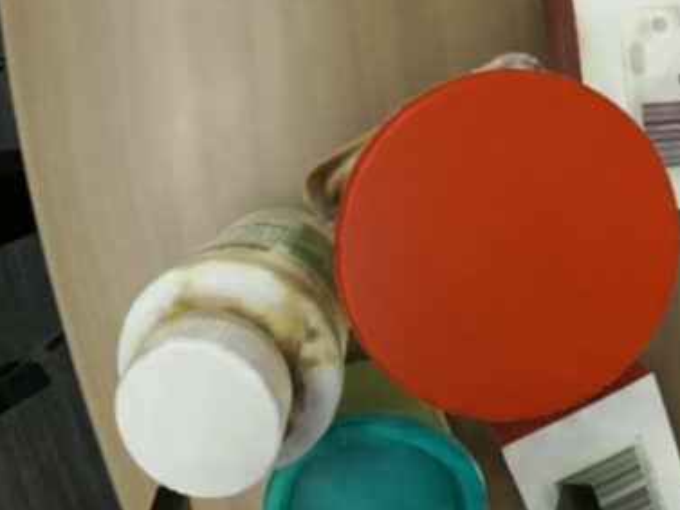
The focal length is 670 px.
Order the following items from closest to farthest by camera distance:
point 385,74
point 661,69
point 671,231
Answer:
1. point 671,231
2. point 661,69
3. point 385,74

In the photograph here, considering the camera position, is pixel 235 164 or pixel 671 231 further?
pixel 235 164

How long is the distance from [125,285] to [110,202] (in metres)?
0.025

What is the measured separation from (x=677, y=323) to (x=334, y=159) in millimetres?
141

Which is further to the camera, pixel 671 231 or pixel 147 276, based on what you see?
pixel 147 276

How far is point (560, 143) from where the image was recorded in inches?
2.91

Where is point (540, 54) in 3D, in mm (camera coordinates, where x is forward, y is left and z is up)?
(174, -55, 56)

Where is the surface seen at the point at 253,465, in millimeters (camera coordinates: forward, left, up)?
(97, 13, -32)

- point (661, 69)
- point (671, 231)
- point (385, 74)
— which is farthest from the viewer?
point (385, 74)

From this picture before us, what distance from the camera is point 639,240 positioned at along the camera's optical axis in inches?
2.99

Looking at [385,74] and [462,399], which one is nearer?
[462,399]

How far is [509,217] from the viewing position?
7.6 cm

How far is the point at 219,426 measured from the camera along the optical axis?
0.096 meters

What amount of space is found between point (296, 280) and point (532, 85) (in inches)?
2.26

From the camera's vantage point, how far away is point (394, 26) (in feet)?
0.572

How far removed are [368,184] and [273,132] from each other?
111 millimetres

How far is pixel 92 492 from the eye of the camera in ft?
4.584

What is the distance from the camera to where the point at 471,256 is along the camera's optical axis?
0.253ft

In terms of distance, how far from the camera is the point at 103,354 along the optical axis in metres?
0.196

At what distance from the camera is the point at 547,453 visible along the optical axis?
0.548 ft

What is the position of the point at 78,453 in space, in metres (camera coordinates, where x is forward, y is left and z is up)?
(1.378, 0.589, -0.439)

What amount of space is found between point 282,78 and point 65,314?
97 mm

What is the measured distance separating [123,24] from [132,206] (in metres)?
0.053
